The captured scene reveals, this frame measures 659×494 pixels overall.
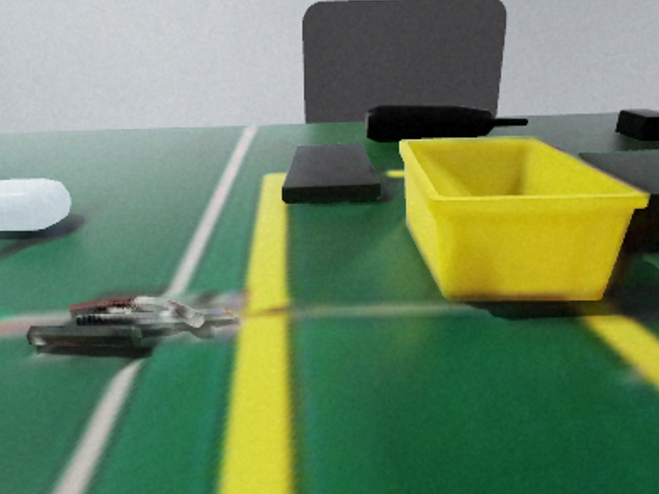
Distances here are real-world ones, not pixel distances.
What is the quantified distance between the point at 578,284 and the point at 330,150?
33.1cm

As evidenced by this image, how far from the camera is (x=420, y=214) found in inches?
12.07

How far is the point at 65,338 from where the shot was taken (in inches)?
8.71

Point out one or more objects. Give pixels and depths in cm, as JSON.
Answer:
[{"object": "black screwdriver", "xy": [379, 129], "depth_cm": 62.7}, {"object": "yellow bin", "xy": [549, 233], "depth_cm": 25.3}]

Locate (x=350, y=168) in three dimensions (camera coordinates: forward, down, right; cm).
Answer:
(46.9, -6.8, 1.9)

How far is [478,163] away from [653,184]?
0.355 ft

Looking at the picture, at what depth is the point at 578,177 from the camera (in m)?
0.31

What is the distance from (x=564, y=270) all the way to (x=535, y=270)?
0.01 m

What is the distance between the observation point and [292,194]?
419 mm

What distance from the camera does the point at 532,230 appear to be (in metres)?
0.25

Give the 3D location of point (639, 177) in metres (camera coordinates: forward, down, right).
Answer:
(0.353, -0.044, 0.205)

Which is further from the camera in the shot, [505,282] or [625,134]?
[625,134]

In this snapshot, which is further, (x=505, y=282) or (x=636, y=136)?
(x=636, y=136)

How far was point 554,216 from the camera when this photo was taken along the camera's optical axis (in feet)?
0.82

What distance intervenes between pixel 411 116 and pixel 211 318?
45.0cm

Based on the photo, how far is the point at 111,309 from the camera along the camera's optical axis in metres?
0.25

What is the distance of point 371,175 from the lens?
0.45 m
